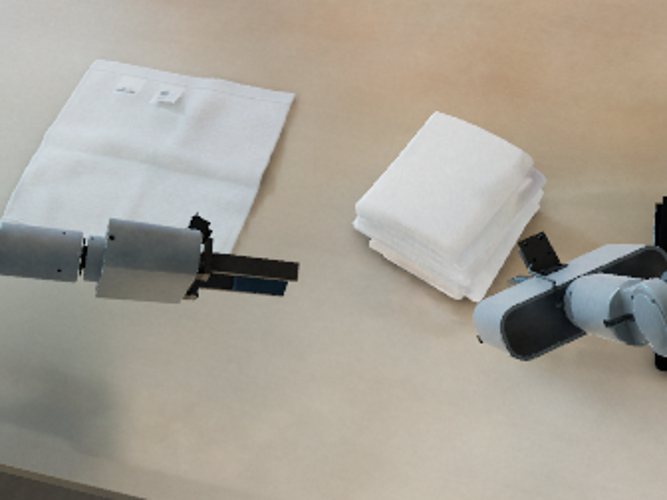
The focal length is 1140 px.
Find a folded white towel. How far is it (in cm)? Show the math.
Position in the image: (435, 201)
Endpoints: (406, 232), (490, 133)
Size in the image = sqrt((490 - 406)^2 + (232 - 133)^2) = 130 px
Actual size ≈ 15.3 cm
Distance from the camera = focal length * actual size / size in the image = 1140 * 15.3 / 130 = 134.2 cm
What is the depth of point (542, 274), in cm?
101.3
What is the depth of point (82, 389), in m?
1.28
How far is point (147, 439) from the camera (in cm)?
124.2
